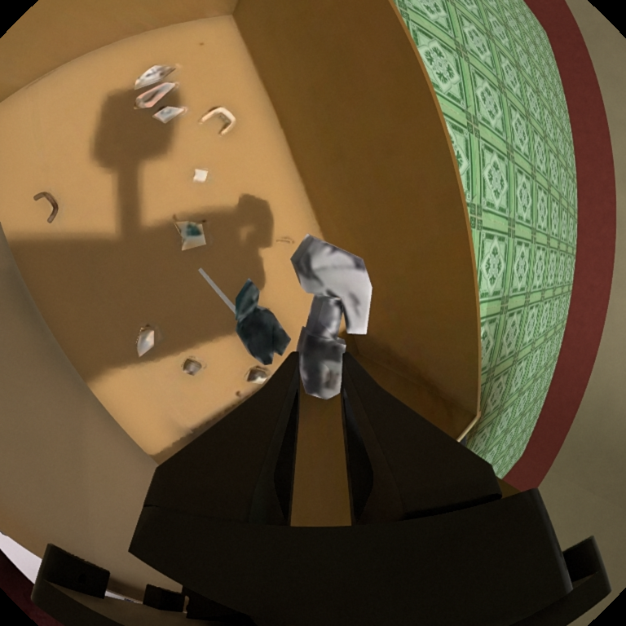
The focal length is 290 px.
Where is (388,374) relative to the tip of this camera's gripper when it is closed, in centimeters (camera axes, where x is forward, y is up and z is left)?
(9.0, -2.5, -5.3)

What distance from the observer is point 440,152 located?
0.086m

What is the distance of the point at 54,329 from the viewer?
0.120m

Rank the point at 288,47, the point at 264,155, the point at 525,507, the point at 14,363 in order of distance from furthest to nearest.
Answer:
the point at 264,155
the point at 288,47
the point at 14,363
the point at 525,507

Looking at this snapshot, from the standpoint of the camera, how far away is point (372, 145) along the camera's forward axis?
0.110 metres

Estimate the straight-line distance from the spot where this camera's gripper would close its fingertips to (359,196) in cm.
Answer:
8.6

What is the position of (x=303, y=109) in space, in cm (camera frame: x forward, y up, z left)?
(13.1, 11.2, 0.5)

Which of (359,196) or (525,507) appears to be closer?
(525,507)

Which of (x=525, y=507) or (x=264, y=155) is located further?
(x=264, y=155)

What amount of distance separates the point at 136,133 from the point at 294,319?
16.1 cm

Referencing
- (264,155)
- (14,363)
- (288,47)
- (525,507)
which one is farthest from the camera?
(264,155)

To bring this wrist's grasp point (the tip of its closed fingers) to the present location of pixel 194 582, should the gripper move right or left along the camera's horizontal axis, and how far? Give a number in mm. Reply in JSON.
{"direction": "left", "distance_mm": 20}

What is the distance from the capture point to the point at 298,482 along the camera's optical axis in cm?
14.8

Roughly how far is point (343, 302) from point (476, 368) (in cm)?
8.3

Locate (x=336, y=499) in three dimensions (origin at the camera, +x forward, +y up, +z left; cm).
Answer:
(13.1, -10.0, -1.2)

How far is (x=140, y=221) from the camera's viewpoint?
0.444 feet

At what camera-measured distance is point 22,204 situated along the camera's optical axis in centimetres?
9.3

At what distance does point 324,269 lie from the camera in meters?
0.098

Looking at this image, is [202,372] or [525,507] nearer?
[525,507]

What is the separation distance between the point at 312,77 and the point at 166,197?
0.337 feet

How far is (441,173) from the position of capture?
91 mm

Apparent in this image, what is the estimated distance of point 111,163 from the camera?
11.7 cm

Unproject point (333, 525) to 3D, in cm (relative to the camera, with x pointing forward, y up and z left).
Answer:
(11.8, -10.8, -1.1)

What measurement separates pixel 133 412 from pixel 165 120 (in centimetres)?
18.2

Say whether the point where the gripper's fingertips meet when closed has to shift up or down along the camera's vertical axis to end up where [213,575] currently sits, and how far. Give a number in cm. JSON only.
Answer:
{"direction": "down", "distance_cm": 1.7}

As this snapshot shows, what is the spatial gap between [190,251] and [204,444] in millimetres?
132

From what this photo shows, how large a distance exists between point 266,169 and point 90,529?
216mm
